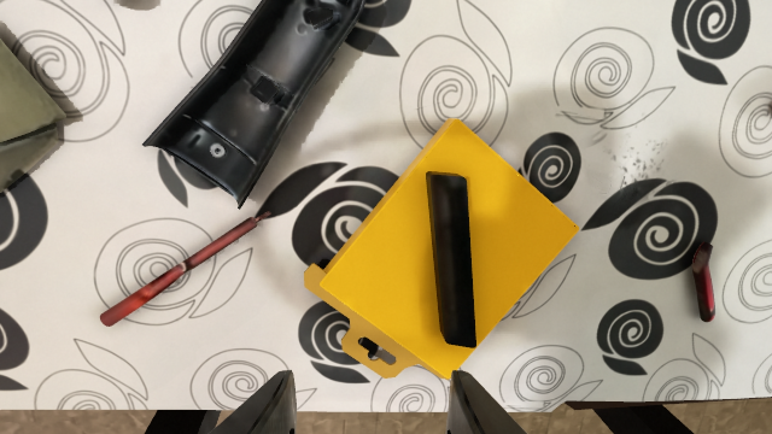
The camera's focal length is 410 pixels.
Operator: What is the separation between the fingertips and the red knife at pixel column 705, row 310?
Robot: The red knife is located 0.292 m from the end effector's fingertips.
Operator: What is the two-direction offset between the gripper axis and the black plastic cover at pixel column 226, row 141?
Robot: To point right at the black plastic cover, I need to shift 0.078 m left and 0.032 m up.
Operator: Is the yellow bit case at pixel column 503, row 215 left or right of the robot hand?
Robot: Horizontally, the yellow bit case at pixel column 503, row 215 is offset from the gripper to the right.
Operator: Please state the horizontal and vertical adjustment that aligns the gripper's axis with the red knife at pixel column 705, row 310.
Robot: To line the gripper up with the red knife at pixel column 705, row 310 in its own frame, it should move 0.224 m right and 0.088 m down.
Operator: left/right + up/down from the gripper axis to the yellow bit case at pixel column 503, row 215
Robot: The sideways and vertical offset from the gripper's axis to the yellow bit case at pixel column 503, row 215 is 0.073 m right and 0.012 m down.
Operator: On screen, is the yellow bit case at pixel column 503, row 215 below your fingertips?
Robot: No.
